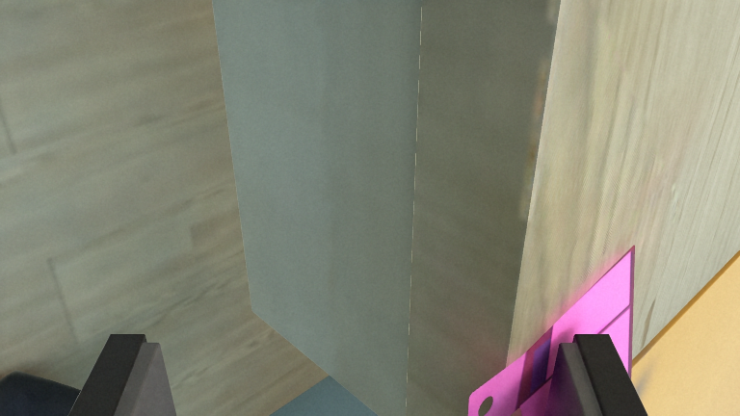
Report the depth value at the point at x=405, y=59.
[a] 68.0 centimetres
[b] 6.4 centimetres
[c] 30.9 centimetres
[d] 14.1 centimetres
[d] 14.1 centimetres
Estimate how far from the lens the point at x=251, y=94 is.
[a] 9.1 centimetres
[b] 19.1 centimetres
[b] 19.1 centimetres
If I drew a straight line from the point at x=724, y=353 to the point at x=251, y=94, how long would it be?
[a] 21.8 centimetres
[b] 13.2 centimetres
[a] 21.8 centimetres
